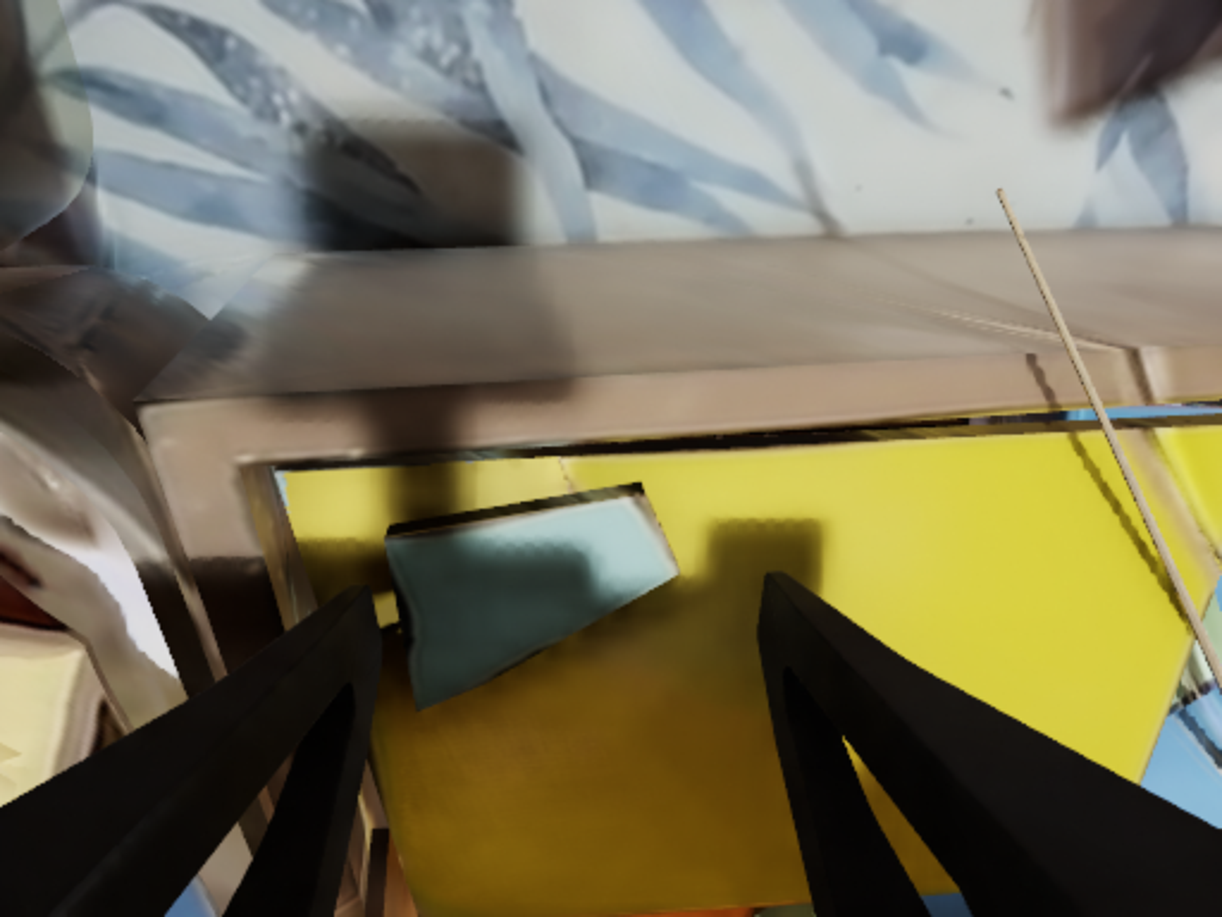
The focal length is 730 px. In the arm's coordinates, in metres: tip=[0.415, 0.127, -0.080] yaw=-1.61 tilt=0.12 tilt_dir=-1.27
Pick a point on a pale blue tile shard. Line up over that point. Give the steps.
Pale blue tile shard: pixel (588, 562)
Spot straight below the gripper: (567, 588)
Gap right in the picture: about 0.003 m
Gap up in the picture: about 0.004 m
Picture right, in the arm's axes = (cos(yaw), sin(yaw)) = (cos(-1.61), sin(-1.61)) = (-0.039, -0.999)
Picture up, in the arm's axes = (-sin(yaw), cos(yaw)) = (0.999, -0.039)
Move = gap right * picture right + gap up * picture up = 0.003 * (-0.039, -0.999) + 0.004 * (0.999, -0.039) = (0.004, -0.003) m
Target = tip + move = (0.415, 0.127) + (0.004, -0.003) = (0.419, 0.124) m
Distance to move = sqrt(0.004^2 + (-0.003)^2) = 0.005 m
Lined up before moving (within 0.02 m)? 0.005 < 0.02, so yes
